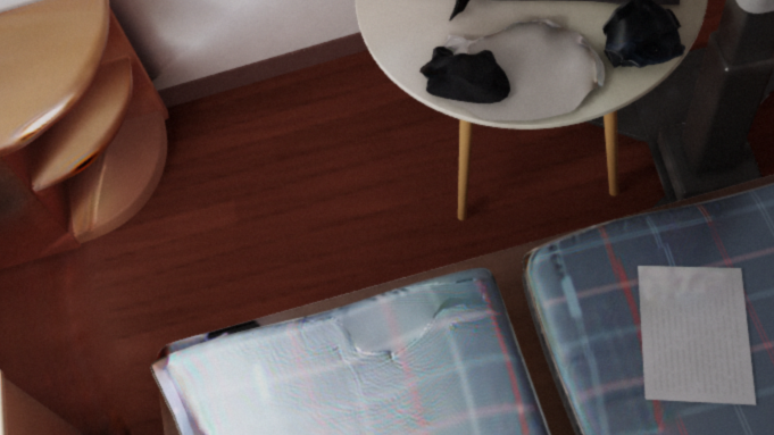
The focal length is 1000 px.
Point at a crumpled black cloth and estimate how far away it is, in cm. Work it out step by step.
Position in the image: (464, 83)
Edges: (419, 72), (508, 78)
Size in the image = √((508 − 419)² + (78 − 72)²) = 89 px
True size ≈ 19.6 cm
Distance from the camera = focal length × true size ÷ size in the image = 1000 × 19.6 ÷ 89 = 220.2 cm
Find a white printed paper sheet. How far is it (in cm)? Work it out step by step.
Position in the image: (718, 357)
Edges: (692, 266), (700, 401)
Size in the image = √((700 − 692)² + (401 − 266)²) = 135 px
True size ≈ 29.4 cm
Distance from the camera = focal length × true size ÷ size in the image = 1000 × 29.4 ÷ 135 = 217.8 cm
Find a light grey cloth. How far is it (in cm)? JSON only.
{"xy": [548, 88], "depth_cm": 219.2}
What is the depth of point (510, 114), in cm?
218.4
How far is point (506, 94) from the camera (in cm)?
219.2
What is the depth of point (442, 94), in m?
2.233
